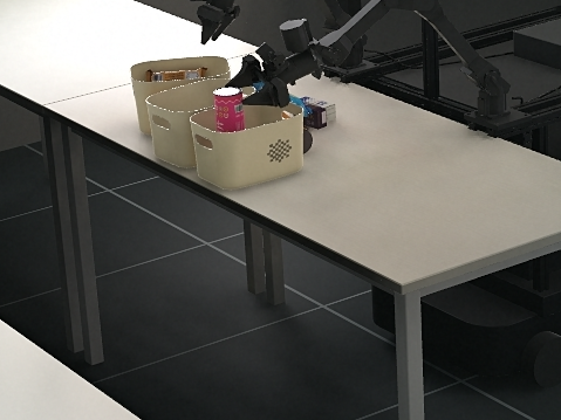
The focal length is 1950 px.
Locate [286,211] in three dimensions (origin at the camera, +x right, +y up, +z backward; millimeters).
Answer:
(13, -3, -4336)

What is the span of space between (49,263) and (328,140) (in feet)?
5.265

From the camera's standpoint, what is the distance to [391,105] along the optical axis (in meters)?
4.979

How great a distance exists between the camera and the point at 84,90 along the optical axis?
17.210 ft

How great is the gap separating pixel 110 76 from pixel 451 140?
1.109 metres

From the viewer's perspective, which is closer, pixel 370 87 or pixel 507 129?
pixel 507 129

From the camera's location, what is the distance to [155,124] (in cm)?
465.0

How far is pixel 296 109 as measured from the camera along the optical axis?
4.566 metres

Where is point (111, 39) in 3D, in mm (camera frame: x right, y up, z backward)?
(-493, 500, -5694)

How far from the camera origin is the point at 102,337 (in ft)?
18.209

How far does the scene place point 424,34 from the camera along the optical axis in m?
4.983

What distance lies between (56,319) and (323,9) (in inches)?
50.33

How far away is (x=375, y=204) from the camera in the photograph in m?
4.345

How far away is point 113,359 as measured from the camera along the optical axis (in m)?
5.410

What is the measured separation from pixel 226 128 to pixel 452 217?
0.584 meters

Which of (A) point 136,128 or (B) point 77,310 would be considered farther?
(B) point 77,310

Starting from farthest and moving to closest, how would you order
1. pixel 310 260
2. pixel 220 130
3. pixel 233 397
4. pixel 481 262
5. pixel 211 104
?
pixel 310 260 > pixel 233 397 > pixel 211 104 > pixel 220 130 > pixel 481 262
